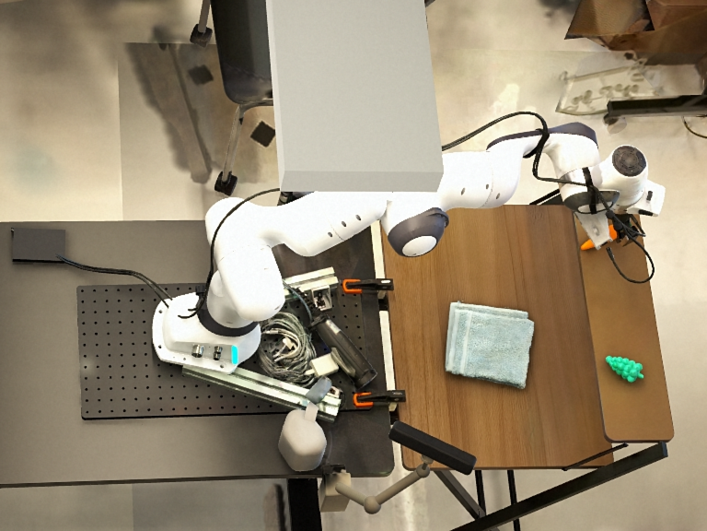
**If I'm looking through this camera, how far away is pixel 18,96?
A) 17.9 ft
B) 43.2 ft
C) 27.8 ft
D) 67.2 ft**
A)

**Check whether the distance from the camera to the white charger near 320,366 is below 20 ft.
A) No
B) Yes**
B)

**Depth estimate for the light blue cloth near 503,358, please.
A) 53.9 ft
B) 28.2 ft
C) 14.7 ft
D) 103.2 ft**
C)

